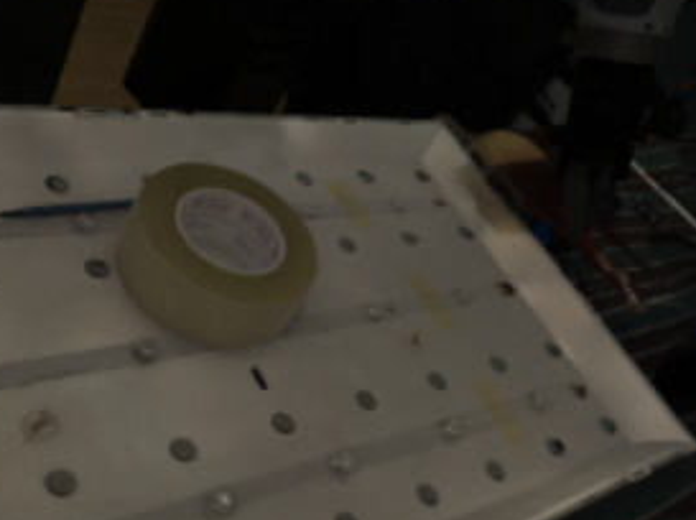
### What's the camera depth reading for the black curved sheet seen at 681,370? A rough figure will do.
About 0.81 meters.

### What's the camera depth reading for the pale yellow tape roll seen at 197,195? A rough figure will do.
About 0.61 meters.

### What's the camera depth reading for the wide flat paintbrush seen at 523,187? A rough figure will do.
About 0.81 meters.

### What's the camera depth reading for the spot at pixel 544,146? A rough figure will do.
About 1.08 meters.

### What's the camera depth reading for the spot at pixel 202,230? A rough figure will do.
About 0.65 meters.

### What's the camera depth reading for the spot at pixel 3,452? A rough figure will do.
About 0.47 meters.

